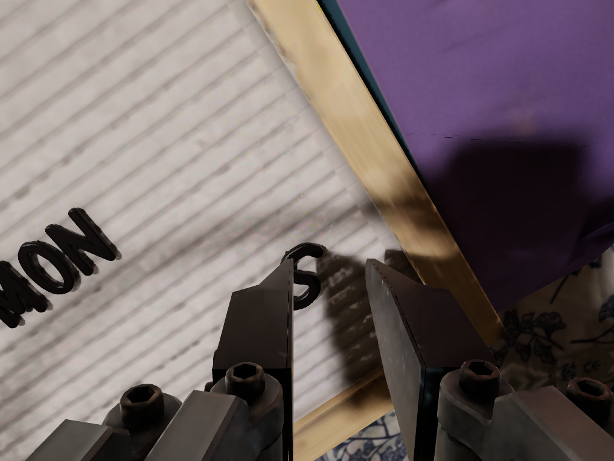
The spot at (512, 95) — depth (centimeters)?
about 16.1 cm

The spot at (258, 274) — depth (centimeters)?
about 15.6 cm

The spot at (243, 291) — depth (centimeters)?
about 9.9 cm

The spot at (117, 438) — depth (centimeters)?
about 5.2 cm

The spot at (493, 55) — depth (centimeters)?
about 15.7 cm

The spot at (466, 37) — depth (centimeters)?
about 15.4 cm

